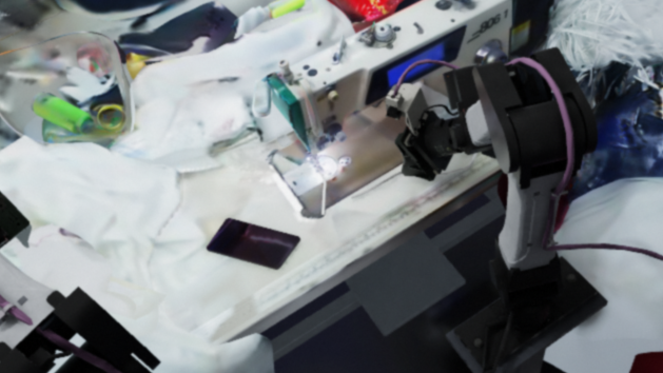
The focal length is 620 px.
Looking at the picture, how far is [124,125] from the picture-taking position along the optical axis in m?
1.256

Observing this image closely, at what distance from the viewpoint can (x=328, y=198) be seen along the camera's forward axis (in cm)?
111.7

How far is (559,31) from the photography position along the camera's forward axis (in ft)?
3.703

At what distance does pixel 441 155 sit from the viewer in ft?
3.282

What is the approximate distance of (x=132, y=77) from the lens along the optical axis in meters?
1.414

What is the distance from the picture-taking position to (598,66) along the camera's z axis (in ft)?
3.500

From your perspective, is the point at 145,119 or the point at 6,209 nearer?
the point at 6,209

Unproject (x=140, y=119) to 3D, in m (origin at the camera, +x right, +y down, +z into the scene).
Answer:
(-0.372, -0.131, 1.223)

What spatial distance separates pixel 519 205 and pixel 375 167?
0.471m

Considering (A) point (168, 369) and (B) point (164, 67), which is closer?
(A) point (168, 369)

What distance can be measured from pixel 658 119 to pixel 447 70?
382 mm

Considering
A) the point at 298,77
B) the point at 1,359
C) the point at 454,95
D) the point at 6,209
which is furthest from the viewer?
the point at 298,77

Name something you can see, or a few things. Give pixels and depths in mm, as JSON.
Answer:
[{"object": "dark phone", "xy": [277, 249], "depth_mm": 1062}, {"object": "green thread spool", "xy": [79, 122], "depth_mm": 1218}, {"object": "clear plastic bin", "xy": [73, 69], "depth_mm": 1289}]

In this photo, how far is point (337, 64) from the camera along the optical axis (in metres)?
0.996

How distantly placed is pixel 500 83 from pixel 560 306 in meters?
0.417

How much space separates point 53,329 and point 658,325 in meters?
0.908

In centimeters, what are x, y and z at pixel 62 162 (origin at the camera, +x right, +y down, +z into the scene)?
(-48.1, -4.3, 113.0)

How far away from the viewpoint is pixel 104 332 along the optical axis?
1.672 feet
